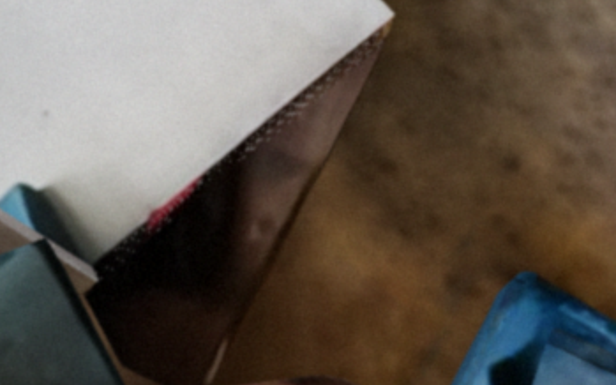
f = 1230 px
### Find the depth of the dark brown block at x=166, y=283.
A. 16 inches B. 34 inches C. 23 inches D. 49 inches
C. 23 inches

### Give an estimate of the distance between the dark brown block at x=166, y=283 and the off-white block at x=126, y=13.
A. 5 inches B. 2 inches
A. 5 inches

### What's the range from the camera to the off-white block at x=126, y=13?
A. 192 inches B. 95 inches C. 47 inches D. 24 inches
D. 24 inches

